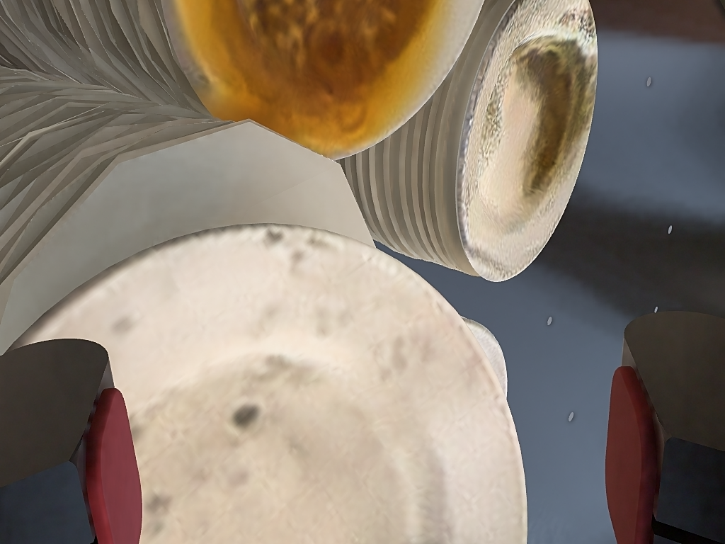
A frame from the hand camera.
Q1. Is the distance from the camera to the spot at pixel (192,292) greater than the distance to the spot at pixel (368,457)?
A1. No

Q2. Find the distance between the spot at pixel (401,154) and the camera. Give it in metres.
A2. 0.580 meters

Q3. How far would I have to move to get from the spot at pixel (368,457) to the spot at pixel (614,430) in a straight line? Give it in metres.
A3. 0.177 meters

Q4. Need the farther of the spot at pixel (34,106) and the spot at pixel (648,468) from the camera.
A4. The spot at pixel (34,106)

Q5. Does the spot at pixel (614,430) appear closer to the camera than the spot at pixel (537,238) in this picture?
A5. Yes

